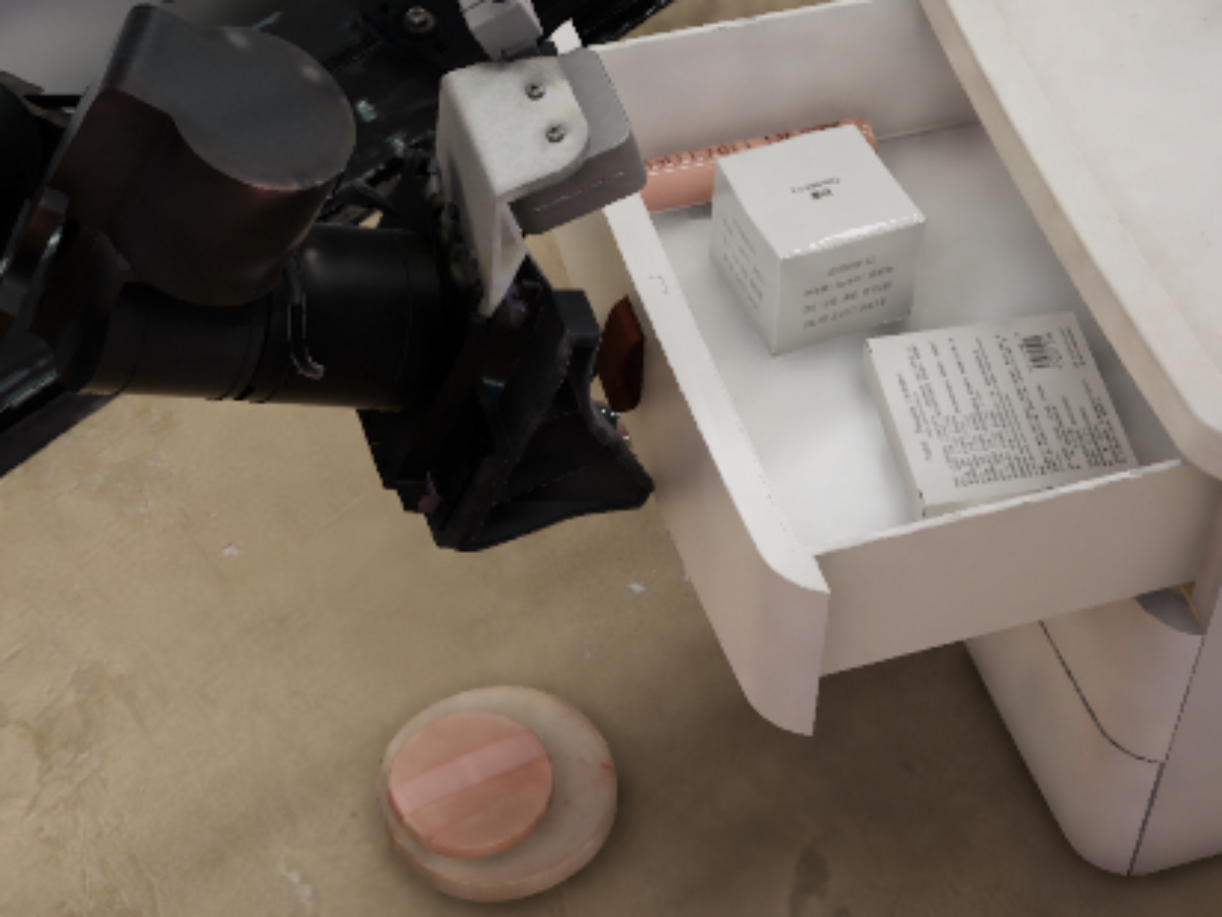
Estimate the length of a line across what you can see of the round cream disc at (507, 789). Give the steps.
Physical size ~ 8.9 cm
Endpoints: (386, 830), (610, 755)
Apparent size = sqrt((610 - 386)**2 + (830 - 755)**2) = 236 px
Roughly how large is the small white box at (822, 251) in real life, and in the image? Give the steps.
Physical size ~ 7.3 cm
Endpoints: (787, 139), (848, 335)
Apparent size = sqrt((848 - 787)**2 + (335 - 139)**2) = 205 px
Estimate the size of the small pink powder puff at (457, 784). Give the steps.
Physical size ~ 6.1 cm
Endpoints: (388, 784), (553, 784)
Apparent size = 553 - 388 = 165 px
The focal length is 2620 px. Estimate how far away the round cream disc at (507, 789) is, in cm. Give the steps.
Depth = focal length * physical size / apparent size = 2620 * 8.9 / 236 = 98.8 cm
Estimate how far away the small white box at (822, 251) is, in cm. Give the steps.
Depth = focal length * physical size / apparent size = 2620 * 7.3 / 205 = 93.3 cm
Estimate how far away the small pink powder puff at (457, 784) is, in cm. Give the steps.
Depth = focal length * physical size / apparent size = 2620 * 6.1 / 165 = 96.9 cm
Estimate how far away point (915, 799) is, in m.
1.01
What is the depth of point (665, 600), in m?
1.06
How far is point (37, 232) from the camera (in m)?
0.73
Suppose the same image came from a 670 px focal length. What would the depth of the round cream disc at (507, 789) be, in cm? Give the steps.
Depth = focal length * physical size / apparent size = 670 * 8.9 / 236 = 25.3 cm
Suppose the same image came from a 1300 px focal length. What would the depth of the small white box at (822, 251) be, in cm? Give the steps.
Depth = focal length * physical size / apparent size = 1300 * 7.3 / 205 = 46.3 cm
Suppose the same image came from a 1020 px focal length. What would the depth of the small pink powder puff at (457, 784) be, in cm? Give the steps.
Depth = focal length * physical size / apparent size = 1020 * 6.1 / 165 = 37.7 cm
